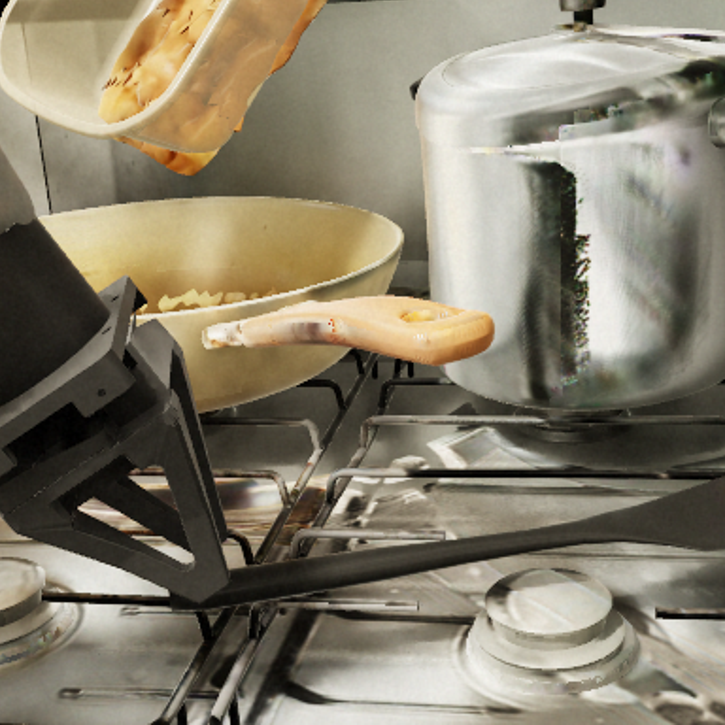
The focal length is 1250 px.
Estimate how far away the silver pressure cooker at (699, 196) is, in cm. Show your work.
True size ≈ 17.3 cm
Opposite edges: (696, 392), (702, 58)
Apparent size = √((702 - 696)² + (392 - 58)²) = 334 px
Distance = focal length · true size / apparent size = 1250 · 17.3 / 334 = 64.7 cm
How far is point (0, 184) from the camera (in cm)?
39.9
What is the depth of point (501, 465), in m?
0.695
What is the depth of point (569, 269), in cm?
62.3
